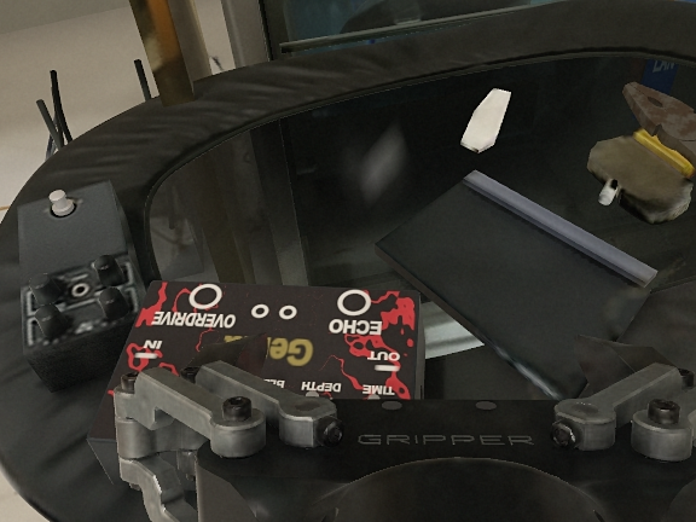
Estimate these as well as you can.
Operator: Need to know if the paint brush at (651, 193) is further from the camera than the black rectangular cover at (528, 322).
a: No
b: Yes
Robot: b
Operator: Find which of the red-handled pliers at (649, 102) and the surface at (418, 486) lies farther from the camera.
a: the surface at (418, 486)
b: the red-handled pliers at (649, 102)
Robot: b
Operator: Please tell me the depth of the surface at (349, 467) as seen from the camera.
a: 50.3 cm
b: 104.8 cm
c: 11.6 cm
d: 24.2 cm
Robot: c
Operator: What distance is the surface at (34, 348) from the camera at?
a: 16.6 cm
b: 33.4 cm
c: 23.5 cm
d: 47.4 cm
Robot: b
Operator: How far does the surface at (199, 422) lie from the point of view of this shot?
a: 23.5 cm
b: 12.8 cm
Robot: b
